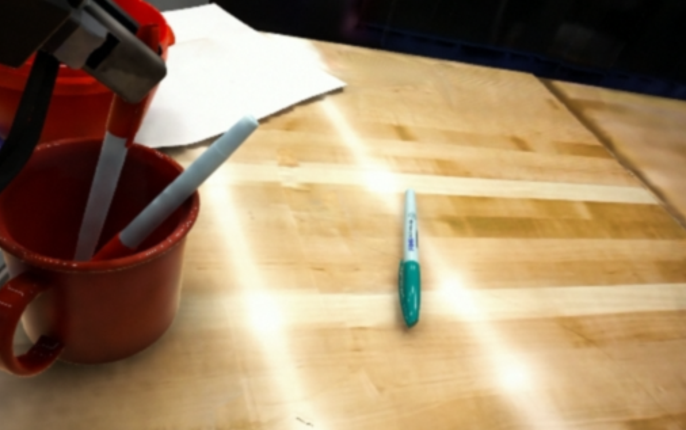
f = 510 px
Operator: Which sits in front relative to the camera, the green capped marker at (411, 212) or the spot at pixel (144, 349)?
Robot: the spot at pixel (144, 349)
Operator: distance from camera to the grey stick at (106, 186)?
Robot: 9.6 inches
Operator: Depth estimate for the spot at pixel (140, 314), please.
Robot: 9.6 inches
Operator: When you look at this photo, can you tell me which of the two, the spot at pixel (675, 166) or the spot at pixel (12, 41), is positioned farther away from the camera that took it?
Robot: the spot at pixel (675, 166)
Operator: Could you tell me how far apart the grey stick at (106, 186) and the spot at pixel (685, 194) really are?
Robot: 23.5 inches
